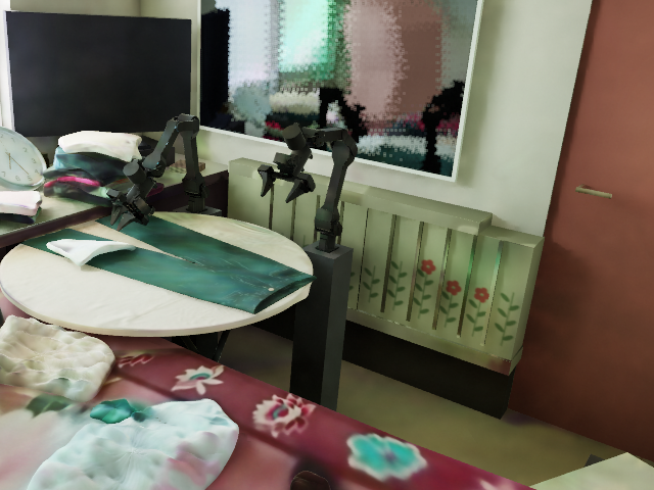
### What's the distance from my viewpoint to the folded cream garment at 109,147? Measure in m.
I'd estimate 2.48 meters.

### Say which is more distant from the camera: the surface at 471,206 or the dark green trousers at 226,273.
The surface at 471,206, I'd say.

### How far is it from the dark green trousers at 226,273 over to the folded cream garment at 109,147? Measure in m.
My estimate is 0.71 meters.

### Does the gap between the lens and the black television screen at 136,62 exceed 4 meters? Write 1 for yes and 0 for no.
0

### The surface at 172,204 — depth? Measure in m.
It's roughly 2.94 meters from the lens.

